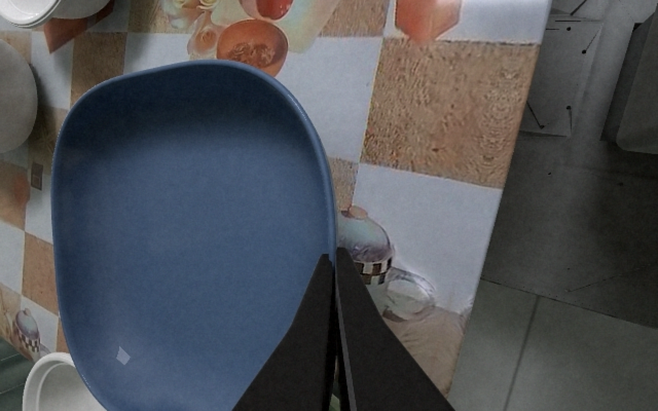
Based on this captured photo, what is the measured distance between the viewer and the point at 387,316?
0.17 m

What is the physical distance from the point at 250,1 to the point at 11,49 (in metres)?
0.24

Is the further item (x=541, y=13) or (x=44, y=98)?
(x=44, y=98)

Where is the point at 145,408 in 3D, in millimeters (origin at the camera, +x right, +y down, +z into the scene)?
(-81, 89, 140)

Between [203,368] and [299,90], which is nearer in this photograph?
[203,368]

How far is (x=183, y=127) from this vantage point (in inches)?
5.44

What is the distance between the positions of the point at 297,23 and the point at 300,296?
0.508 ft

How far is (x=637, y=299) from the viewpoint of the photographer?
13.65 inches

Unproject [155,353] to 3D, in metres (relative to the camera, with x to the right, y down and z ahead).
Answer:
(-0.085, 0.073, 0.156)

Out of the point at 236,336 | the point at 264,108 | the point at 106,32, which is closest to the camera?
the point at 264,108

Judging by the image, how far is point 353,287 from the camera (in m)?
0.07

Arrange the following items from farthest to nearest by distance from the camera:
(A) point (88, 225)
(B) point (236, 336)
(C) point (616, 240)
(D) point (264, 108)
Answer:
(C) point (616, 240), (A) point (88, 225), (B) point (236, 336), (D) point (264, 108)

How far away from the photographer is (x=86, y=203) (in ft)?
0.51

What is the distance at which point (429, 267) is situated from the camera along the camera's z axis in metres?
0.16

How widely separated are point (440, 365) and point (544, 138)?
32.6 cm

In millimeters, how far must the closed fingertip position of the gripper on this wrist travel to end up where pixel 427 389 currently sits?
55

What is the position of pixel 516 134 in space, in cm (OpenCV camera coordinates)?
(8.5, -3.2, 14.4)

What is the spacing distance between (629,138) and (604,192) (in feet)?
0.45

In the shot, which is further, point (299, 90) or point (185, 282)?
point (299, 90)

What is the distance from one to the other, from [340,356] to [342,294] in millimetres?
23

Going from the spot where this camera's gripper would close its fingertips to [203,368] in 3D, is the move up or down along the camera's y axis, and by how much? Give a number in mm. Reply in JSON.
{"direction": "down", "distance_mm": 56}

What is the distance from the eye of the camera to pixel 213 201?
0.14 m

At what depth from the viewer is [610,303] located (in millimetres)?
357

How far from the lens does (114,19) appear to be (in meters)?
0.25

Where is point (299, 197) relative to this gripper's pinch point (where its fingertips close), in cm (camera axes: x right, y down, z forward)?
(-1.2, -2.1, 2.0)

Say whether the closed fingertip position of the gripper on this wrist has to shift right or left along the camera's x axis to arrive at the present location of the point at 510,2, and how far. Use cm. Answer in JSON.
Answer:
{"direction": "right", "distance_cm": 7.9}

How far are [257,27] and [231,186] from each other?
12.2cm
